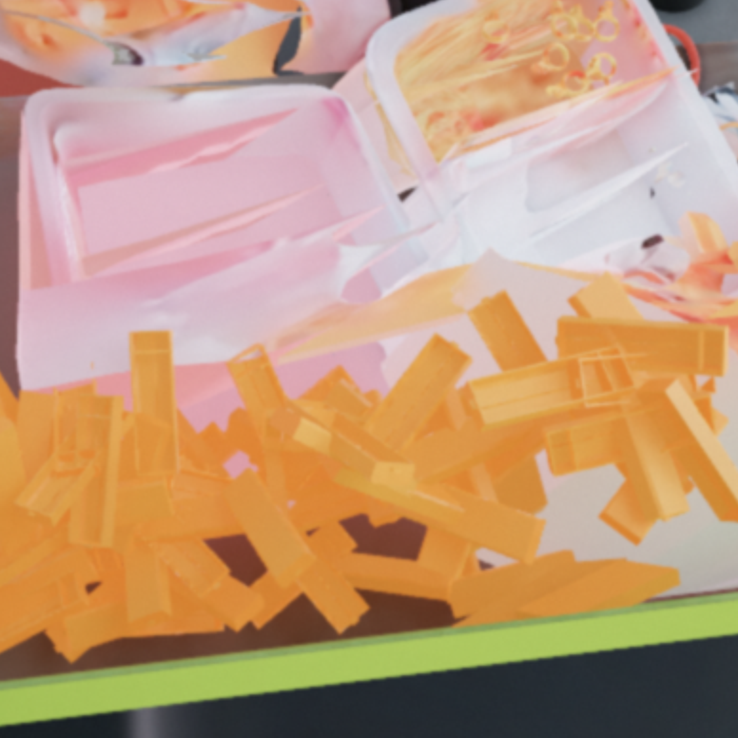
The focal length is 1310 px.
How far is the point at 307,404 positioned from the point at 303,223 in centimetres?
33.2

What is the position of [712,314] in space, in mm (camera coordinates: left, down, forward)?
(-259, -41, 1004)

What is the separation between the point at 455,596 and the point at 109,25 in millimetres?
619

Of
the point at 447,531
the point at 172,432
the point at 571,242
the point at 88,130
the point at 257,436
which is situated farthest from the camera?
the point at 571,242

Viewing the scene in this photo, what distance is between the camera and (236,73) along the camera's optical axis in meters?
1.298

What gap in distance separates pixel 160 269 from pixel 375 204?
0.195 metres

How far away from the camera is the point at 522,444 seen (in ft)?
2.989

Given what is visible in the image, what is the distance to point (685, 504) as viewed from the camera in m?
0.853

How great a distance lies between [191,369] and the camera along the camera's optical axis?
101.5 cm

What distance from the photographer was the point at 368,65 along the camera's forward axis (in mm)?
1108

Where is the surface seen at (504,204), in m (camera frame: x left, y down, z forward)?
(-0.122, -0.148, 1.186)

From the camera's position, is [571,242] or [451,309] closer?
[451,309]

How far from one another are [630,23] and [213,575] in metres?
0.601

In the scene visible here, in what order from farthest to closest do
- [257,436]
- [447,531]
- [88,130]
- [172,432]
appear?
[88,130], [257,436], [172,432], [447,531]

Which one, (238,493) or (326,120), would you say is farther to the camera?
(326,120)

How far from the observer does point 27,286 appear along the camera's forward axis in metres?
1.040

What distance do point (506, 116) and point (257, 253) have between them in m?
0.304

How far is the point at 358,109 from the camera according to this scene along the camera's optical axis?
3.751 ft

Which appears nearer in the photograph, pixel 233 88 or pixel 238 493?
pixel 238 493

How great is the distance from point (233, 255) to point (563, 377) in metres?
0.323

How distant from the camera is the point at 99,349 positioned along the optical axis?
3.275 ft

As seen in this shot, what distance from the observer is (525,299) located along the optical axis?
0.993 metres

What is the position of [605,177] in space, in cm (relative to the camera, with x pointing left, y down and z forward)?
(-21.7, -17.5, 121.7)
